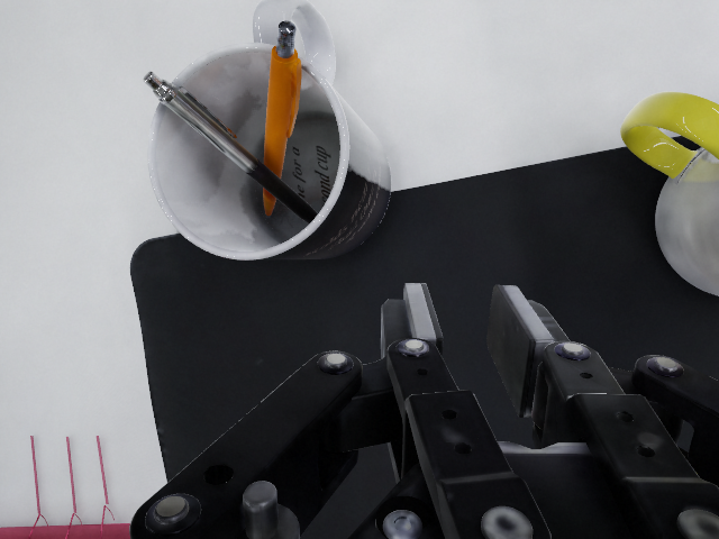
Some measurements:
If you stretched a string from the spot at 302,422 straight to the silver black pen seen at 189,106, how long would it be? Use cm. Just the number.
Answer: 17.0
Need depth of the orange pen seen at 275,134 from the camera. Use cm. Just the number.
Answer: 24.5
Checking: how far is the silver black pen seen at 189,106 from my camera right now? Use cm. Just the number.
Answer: 22.9
